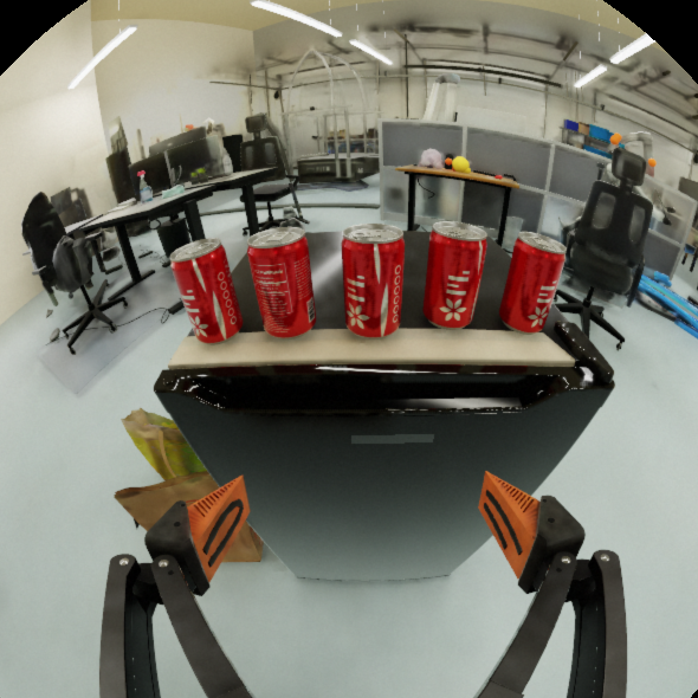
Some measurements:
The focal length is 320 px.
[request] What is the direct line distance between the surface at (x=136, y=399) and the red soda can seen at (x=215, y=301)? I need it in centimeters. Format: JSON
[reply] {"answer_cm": 149.8}
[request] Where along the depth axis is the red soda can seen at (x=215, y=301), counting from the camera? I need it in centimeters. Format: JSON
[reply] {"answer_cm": 28.8}
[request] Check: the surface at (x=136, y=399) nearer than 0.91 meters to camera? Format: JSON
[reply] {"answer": false}
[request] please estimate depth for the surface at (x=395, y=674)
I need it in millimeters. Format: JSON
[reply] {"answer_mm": 522}
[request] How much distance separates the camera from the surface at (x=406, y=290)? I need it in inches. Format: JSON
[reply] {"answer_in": 15.5}
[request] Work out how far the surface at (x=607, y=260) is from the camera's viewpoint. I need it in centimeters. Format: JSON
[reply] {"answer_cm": 137.1}
